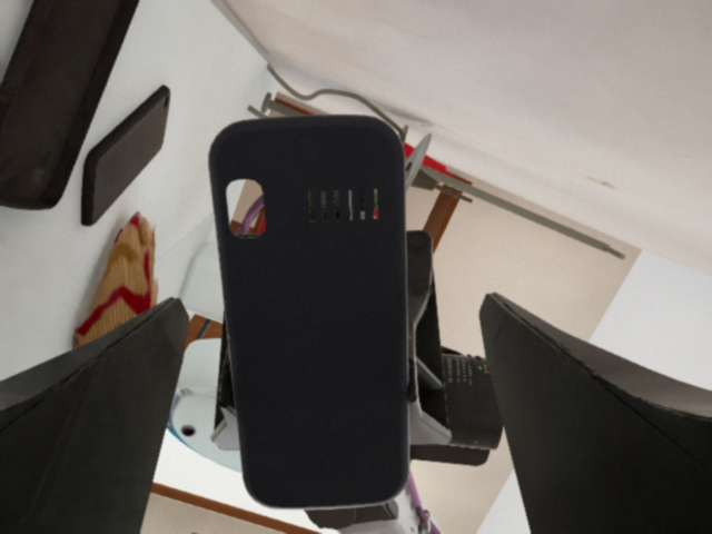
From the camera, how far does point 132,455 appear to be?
0.384 feet

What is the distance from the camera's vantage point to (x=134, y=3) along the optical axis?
251 millimetres

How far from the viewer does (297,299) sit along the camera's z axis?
145mm

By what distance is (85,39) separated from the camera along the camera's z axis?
0.23 meters

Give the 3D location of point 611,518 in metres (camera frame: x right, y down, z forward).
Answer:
(0.042, 0.041, 0.086)

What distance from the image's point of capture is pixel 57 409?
0.09 metres

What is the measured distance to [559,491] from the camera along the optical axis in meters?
0.10

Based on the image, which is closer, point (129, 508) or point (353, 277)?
point (129, 508)

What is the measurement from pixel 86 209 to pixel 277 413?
0.21m

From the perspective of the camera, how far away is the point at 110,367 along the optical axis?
10.6cm

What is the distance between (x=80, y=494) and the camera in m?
0.10

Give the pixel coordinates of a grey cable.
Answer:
(320, 92)

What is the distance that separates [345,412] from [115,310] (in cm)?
26.8

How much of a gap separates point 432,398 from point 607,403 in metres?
0.15

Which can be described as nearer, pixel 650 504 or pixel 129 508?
pixel 650 504

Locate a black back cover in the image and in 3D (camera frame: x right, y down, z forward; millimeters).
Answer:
(324,364), at (-9, 28, 150)

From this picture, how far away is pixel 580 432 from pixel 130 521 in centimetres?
9.8

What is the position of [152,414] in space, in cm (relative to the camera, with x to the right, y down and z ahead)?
(-5.0, 3.6, 12.8)

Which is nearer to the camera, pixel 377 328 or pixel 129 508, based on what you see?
pixel 129 508
